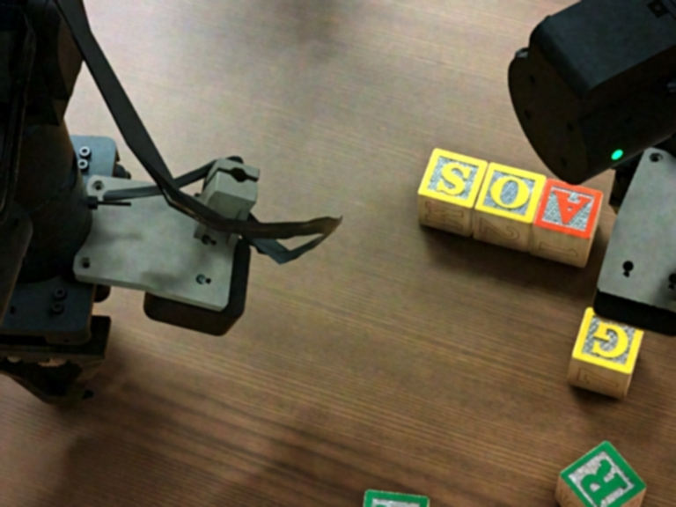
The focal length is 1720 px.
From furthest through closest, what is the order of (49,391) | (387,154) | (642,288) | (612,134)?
1. (387,154)
2. (49,391)
3. (642,288)
4. (612,134)

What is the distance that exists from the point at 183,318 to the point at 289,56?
23.7 cm

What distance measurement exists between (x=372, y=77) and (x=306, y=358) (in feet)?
0.58

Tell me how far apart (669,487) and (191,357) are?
24.6 centimetres

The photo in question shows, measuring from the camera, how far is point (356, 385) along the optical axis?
860mm

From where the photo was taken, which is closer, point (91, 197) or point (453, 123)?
point (91, 197)

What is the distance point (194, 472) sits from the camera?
840 millimetres

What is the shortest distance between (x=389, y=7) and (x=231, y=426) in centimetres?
27.0

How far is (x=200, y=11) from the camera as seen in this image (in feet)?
3.21

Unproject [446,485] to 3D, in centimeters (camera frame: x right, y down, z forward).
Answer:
(5.3, 11.2, 83.2)

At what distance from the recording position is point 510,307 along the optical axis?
0.88 metres

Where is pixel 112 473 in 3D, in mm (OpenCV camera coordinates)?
(-111, 108, 841)

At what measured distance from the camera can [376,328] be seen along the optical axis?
875mm

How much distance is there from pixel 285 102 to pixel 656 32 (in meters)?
0.33

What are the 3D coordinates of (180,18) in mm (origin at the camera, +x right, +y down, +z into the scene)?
(-89, -133, 976)

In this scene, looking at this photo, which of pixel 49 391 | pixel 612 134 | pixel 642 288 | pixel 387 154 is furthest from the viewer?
pixel 387 154

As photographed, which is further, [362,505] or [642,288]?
[362,505]

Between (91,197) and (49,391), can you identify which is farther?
(49,391)

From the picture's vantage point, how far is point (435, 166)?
88.7 centimetres

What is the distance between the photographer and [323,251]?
0.90 metres

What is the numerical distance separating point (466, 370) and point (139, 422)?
16.5cm

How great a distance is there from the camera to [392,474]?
836 millimetres

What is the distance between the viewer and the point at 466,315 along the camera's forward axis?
34.54 inches
